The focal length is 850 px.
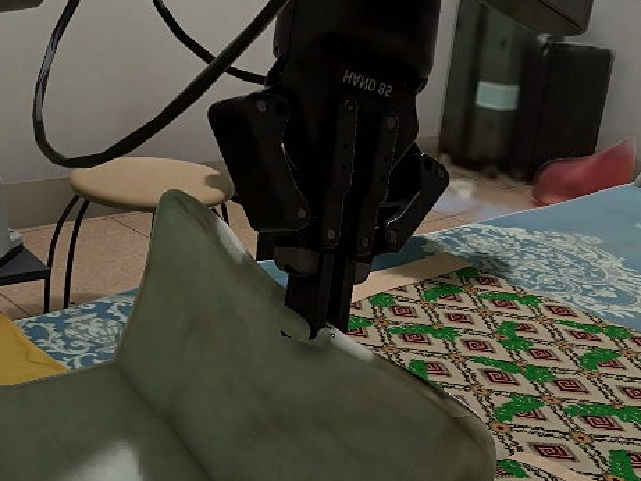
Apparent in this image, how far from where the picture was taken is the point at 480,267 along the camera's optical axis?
1.21 metres

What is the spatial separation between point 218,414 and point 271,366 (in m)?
0.06

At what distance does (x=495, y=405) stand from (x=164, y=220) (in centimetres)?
44.0

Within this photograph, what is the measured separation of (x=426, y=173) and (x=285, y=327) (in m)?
0.10

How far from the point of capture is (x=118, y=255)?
2292 mm

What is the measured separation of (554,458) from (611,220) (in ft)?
2.63

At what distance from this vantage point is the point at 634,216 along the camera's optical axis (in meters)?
1.48

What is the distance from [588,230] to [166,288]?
3.425 feet

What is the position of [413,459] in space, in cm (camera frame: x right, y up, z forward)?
(3.6, -8.4, 32.4)

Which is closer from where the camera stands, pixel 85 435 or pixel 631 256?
pixel 85 435

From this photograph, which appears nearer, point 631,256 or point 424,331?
point 424,331

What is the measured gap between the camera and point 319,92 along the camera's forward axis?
1.199ft

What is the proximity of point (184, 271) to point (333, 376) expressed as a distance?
16.3cm

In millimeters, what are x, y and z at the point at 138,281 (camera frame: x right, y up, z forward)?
(-453, -102, 2136)

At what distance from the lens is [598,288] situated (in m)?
1.17

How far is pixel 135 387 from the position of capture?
0.52m

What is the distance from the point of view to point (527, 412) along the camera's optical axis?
0.82m

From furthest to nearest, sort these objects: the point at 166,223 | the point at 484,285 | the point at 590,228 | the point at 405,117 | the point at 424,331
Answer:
the point at 590,228 → the point at 484,285 → the point at 424,331 → the point at 166,223 → the point at 405,117

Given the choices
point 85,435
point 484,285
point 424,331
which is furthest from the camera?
point 484,285

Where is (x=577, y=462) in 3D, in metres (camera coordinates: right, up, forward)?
(0.227, -0.196, 0.744)

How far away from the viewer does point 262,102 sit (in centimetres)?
34.1

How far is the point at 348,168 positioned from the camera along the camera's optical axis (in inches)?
14.46
